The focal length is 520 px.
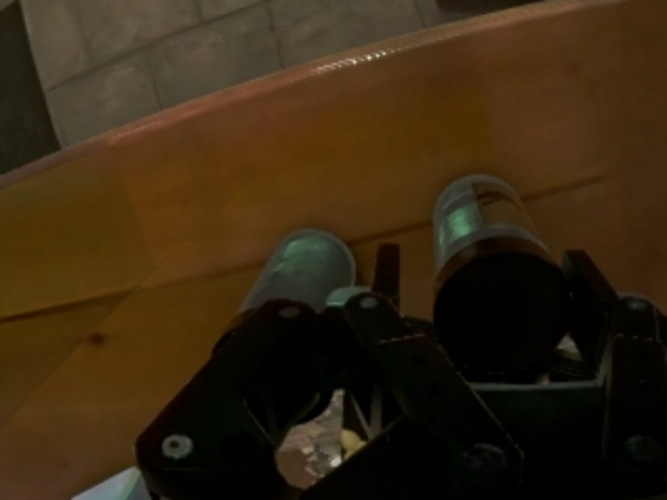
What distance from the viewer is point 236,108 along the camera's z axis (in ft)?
0.760

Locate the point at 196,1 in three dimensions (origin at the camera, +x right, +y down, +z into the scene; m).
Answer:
(-0.325, -0.549, 1.056)

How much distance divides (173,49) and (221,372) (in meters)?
1.171

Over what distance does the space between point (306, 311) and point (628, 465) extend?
0.077 meters

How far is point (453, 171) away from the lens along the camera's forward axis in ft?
0.751

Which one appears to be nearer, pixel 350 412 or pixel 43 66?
pixel 350 412

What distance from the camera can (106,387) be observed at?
1.046ft

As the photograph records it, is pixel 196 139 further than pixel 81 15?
No

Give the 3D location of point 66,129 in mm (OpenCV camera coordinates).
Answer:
(-716, -293, 1232)

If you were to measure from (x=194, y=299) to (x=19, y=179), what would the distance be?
0.415 feet

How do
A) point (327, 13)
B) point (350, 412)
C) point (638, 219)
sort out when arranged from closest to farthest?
1. point (350, 412)
2. point (638, 219)
3. point (327, 13)

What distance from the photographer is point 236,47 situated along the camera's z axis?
1084 mm

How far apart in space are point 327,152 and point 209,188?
6.2 cm

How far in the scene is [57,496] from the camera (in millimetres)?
394

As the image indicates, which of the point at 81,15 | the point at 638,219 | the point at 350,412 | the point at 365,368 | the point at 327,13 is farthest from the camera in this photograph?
the point at 81,15

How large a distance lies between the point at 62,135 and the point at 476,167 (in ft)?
4.306

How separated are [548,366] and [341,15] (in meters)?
1.006

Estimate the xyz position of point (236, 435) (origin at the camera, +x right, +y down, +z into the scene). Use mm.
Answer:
(-17, 32, 85)

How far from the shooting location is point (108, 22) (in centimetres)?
110.5

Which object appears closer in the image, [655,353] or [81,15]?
[655,353]

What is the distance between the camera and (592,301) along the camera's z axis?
0.430 ft

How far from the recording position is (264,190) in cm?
24.6

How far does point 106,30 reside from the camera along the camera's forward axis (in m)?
1.114
